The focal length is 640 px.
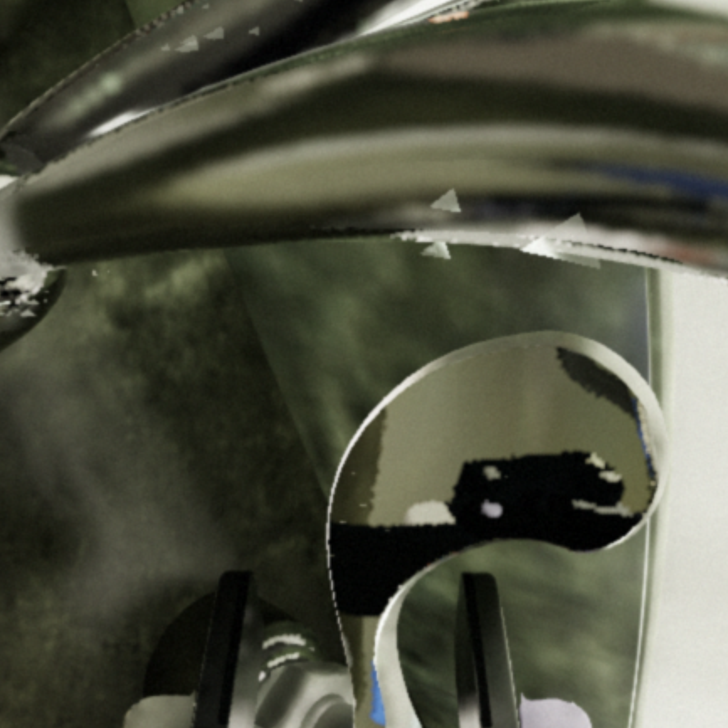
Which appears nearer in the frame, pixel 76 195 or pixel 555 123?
pixel 555 123

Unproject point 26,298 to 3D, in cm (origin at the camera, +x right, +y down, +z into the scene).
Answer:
(-4.1, -1.0, 7.1)

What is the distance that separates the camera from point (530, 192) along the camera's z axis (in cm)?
2.3

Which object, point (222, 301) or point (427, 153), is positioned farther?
point (222, 301)

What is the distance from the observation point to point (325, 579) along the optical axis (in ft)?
0.648

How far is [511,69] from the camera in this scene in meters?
0.021

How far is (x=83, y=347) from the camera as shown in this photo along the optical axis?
0.416 feet

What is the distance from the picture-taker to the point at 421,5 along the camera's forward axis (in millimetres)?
69

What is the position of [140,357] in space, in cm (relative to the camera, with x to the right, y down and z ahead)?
(-5.0, -0.3, 13.9)

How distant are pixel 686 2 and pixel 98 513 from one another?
14.0 centimetres

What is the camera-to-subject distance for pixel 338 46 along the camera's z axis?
2.9cm

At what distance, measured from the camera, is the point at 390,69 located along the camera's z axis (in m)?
0.025

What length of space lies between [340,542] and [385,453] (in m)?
0.022

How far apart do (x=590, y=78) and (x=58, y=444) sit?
0.128m

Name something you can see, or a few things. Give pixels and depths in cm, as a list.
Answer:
- faucet handle (532, 434): 7.6 cm

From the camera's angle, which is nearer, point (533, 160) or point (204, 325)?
point (533, 160)

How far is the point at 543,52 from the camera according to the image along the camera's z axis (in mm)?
20
